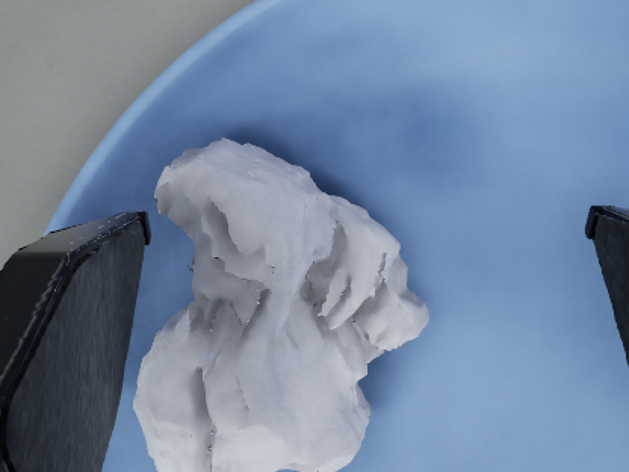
### How far off is the surface at (303,363) from whoever took this picture?
A: 2.2 cm B: 3.9 cm C: 12.1 cm D: 6.8 cm
C: 12.1 cm

### how far away is the surface at (219,183) from the camera in this shot
A: 7.6 cm B: 10.8 cm C: 15.4 cm
B: 10.8 cm

### Estimate the camera's range to the surface at (173,250).
A: 25.3 cm B: 4.1 cm C: 13.8 cm D: 7.6 cm
C: 13.8 cm

### How far away from the viewer does the surface at (215,229) sit?
A: 37.6 cm B: 10.9 cm C: 20.3 cm D: 69.7 cm
B: 10.9 cm

### From the camera's point of view, is the surface at (616,354) or the surface at (26,377) farther away?
A: the surface at (616,354) B: the surface at (26,377)
A: the surface at (616,354)

### From the surface at (215,229), how far is the surface at (173,250)?
A: 3.2 cm B: 1.5 cm
A: 3.2 cm

